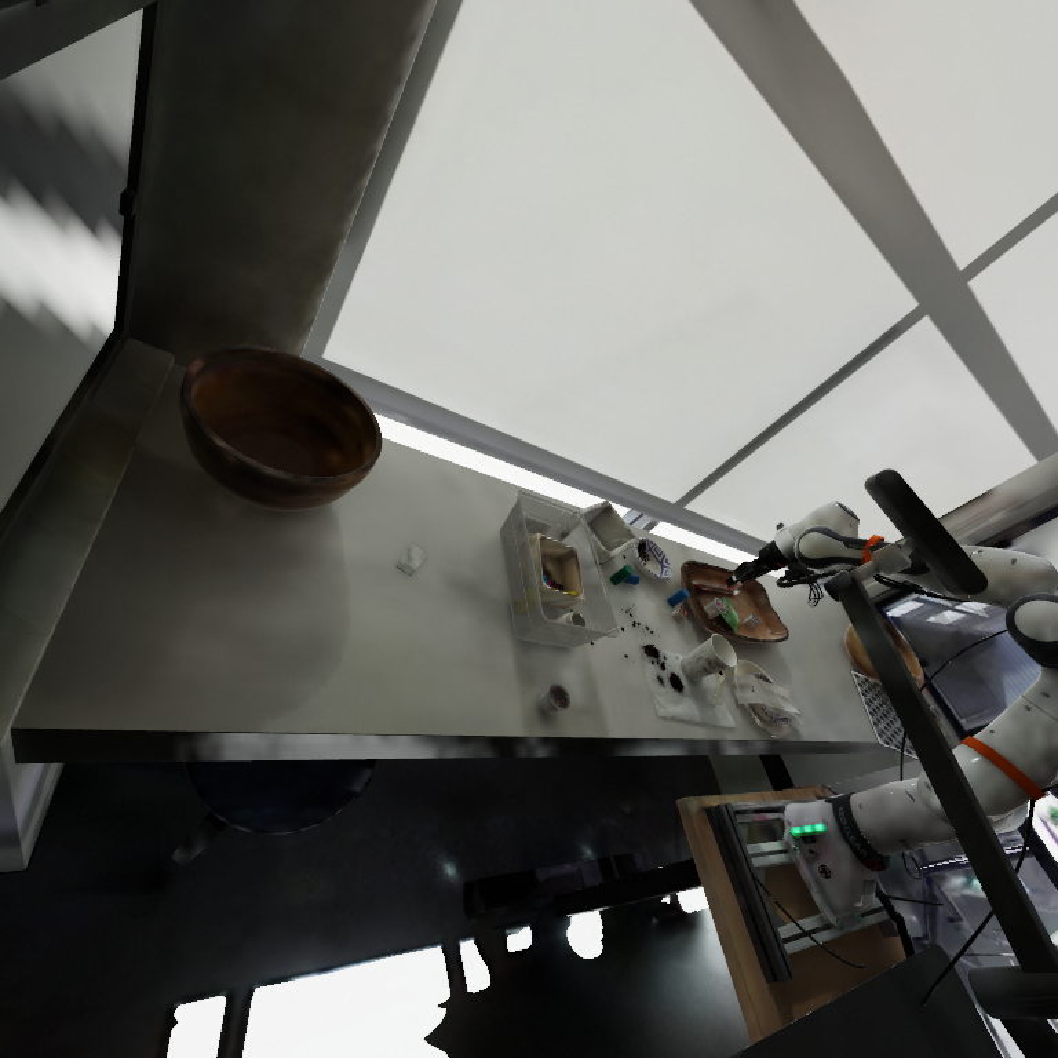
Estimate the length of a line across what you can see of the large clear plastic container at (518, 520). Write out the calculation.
Physical size ~ 35.0 cm
Edges: (530, 493), (571, 647)
Apparent size = sqrt((571 - 530)**2 + (647 - 493)**2) = 159 px
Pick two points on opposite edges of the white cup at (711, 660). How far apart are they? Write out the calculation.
Physical size ~ 13.4 cm
Edges: (688, 678), (731, 645)
Apparent size = sqrt((731 - 688)**2 + (678 - 645)**2) = 54 px
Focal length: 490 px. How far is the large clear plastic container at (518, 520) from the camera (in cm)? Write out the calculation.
Depth = focal length * physical size / apparent size = 490 * 35.0 / 159 = 107.9 cm
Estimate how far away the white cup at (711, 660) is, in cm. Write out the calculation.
Depth = focal length * physical size / apparent size = 490 * 13.4 / 54 = 121.6 cm
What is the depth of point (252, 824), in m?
0.857
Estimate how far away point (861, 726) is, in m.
1.665
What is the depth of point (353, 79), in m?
0.654
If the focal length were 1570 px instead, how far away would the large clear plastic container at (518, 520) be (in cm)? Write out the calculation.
Depth = focal length * physical size / apparent size = 1570 * 35.0 / 159 = 345.6 cm
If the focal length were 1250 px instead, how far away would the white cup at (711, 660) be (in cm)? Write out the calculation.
Depth = focal length * physical size / apparent size = 1250 * 13.4 / 54 = 310.2 cm
